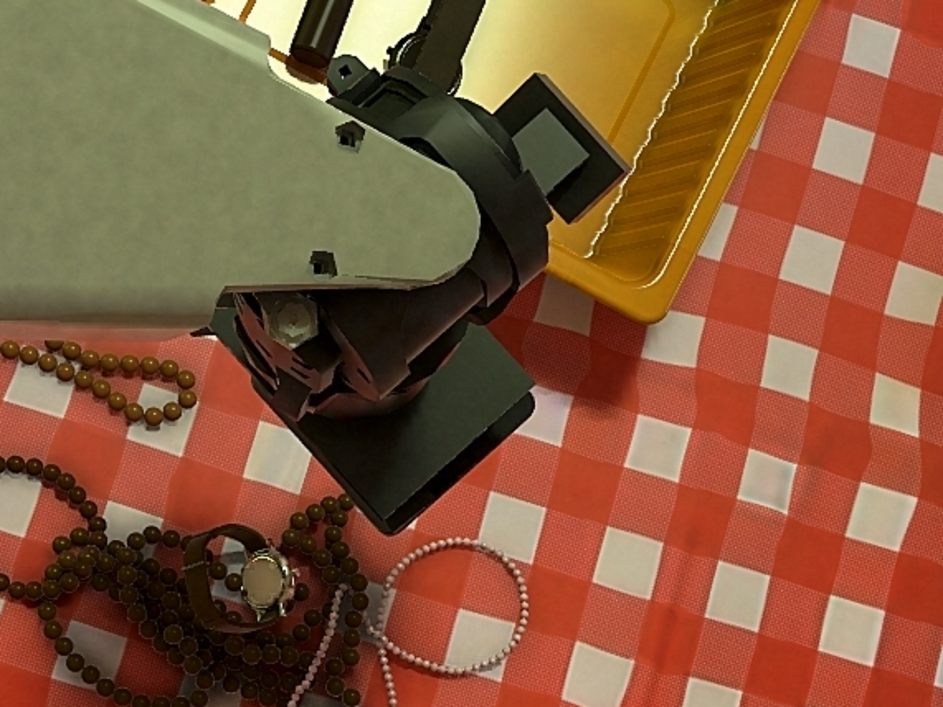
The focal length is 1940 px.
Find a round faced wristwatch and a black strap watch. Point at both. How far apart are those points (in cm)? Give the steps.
Round faced wristwatch: at (278, 583), depth ≈ 79.4 cm
Black strap watch: at (446, 7), depth ≈ 82.5 cm
Difference in the image plane ≈ 25.5 cm
Depth difference = 82.5 − 79.4 = 3.1 cm
Distance = √(difference in the image plane² + depth difference²) = √(25.5² + 3.1²) = 25.7 cm
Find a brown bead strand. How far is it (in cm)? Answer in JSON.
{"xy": [156, 413], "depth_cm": 80.7}
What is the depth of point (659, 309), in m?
0.79
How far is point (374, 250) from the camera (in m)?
0.45
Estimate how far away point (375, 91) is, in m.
0.49
